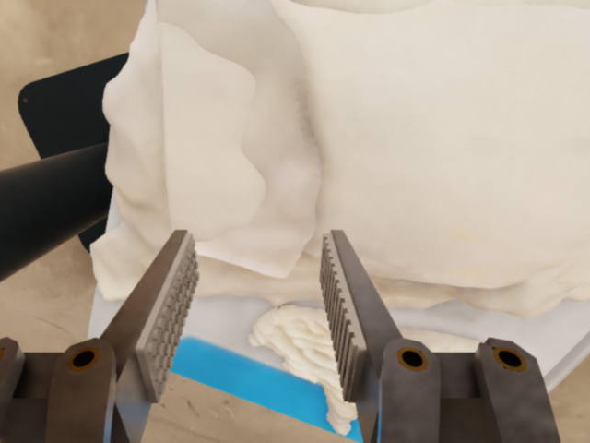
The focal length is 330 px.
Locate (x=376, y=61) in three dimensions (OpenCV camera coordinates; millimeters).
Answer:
(50, -98, 207)

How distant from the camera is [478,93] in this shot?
0.681 ft

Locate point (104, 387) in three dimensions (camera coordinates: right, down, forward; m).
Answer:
(-0.036, 0.031, 0.060)

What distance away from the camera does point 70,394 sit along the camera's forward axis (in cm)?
5.8

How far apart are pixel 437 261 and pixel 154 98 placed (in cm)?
24.6

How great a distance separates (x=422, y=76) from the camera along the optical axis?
20.7 cm

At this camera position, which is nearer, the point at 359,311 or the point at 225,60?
the point at 359,311

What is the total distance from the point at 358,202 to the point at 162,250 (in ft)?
0.51

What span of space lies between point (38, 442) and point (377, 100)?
8.54 inches

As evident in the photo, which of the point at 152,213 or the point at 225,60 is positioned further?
the point at 152,213

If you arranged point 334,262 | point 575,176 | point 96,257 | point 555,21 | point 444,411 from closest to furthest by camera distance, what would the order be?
point 444,411 → point 334,262 → point 555,21 → point 575,176 → point 96,257

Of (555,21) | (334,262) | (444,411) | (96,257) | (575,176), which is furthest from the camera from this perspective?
(96,257)

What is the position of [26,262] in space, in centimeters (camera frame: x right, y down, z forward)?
(-41.1, 6.3, 47.5)

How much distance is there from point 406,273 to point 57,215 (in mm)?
541

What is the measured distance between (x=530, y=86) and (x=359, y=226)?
13.1 centimetres

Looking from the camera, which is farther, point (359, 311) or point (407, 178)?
point (407, 178)

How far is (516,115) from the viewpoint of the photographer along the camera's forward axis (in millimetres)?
211

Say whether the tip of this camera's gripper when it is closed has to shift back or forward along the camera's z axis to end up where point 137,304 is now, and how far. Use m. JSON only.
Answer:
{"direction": "back", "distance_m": 0.044}

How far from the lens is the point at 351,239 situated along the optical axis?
9.74 inches

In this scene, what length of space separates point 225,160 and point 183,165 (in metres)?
0.03

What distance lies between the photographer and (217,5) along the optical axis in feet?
0.63

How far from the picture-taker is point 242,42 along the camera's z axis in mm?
199

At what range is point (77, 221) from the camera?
56.6 cm

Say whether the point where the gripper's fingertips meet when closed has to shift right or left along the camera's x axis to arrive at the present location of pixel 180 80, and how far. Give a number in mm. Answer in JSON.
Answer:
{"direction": "left", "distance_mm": 61}

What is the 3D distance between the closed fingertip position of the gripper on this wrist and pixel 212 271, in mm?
203

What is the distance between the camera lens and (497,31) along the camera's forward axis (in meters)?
0.20

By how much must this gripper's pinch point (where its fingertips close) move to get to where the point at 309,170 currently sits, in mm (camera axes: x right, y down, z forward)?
(23, -47, 86)
